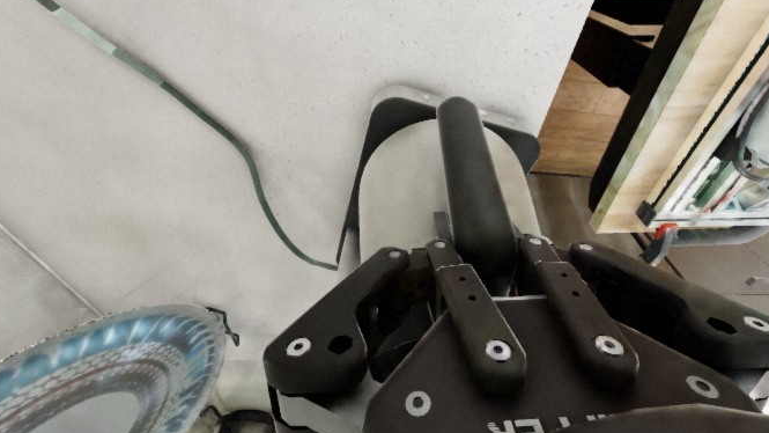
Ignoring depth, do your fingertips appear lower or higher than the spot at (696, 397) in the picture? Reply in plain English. In the picture, the fingertips appear higher than the spot at (696, 397).
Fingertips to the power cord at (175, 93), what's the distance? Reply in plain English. The power cord at (175, 93) is 29.4 cm away.
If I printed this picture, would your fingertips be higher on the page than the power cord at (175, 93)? No.
